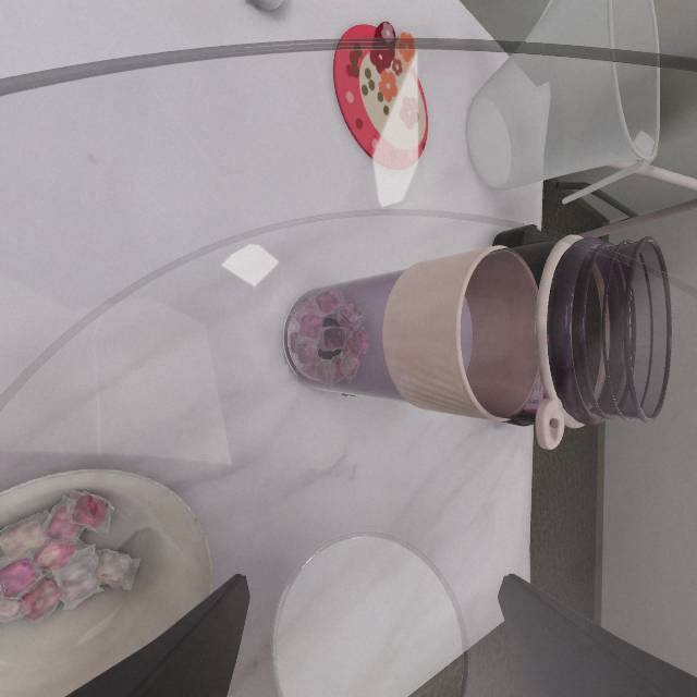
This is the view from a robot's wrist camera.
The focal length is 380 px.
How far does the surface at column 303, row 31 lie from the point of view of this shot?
27.7 cm or so.
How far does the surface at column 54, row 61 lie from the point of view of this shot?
18.5 cm or so.
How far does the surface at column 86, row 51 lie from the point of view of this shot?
19.3 cm or so.
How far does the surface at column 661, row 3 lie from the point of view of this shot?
124.5 cm or so.
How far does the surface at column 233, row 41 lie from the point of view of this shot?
24.3 cm or so.
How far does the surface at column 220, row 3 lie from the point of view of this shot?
23.7 cm or so.
